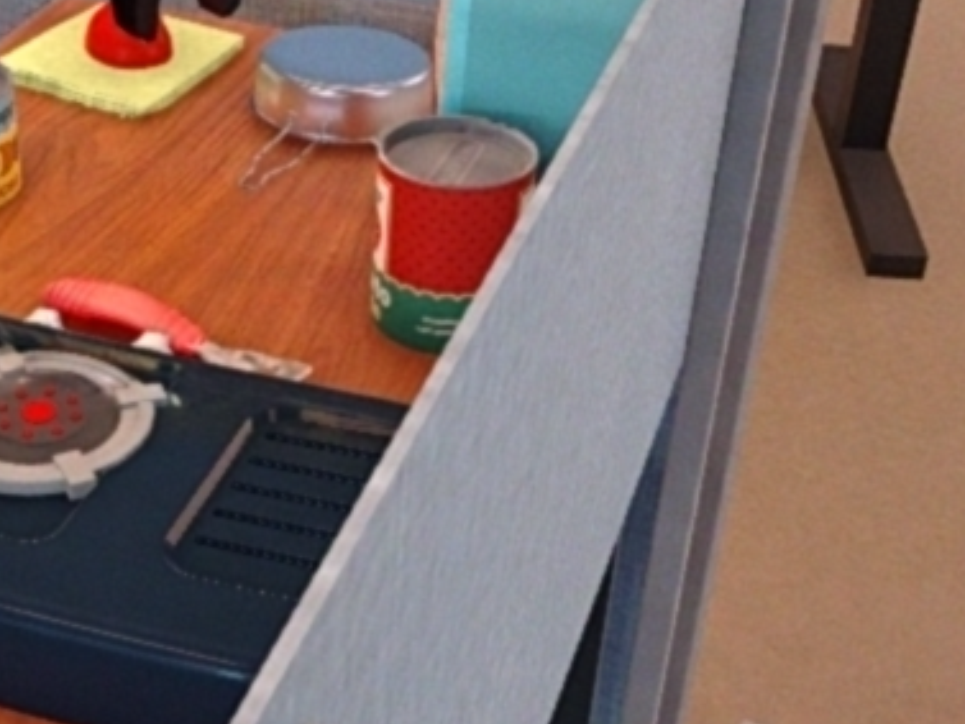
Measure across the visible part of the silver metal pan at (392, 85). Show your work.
True span ≈ 9.6 cm
Edges: (256, 116), (424, 51)
Span in pixels = √((424 - 256)² + (116 - 51)²) = 180 px
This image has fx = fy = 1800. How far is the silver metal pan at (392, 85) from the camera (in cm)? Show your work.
Distance from the camera = focal length · true span / span in pixels = 1800 · 9.6 / 180 = 96.0 cm
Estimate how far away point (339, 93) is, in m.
0.902
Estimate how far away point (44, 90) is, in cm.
96.5
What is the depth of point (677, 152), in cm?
70.7
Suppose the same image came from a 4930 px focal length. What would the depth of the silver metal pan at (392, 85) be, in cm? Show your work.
Distance from the camera = focal length · true span / span in pixels = 4930 · 9.6 / 180 = 262.9 cm
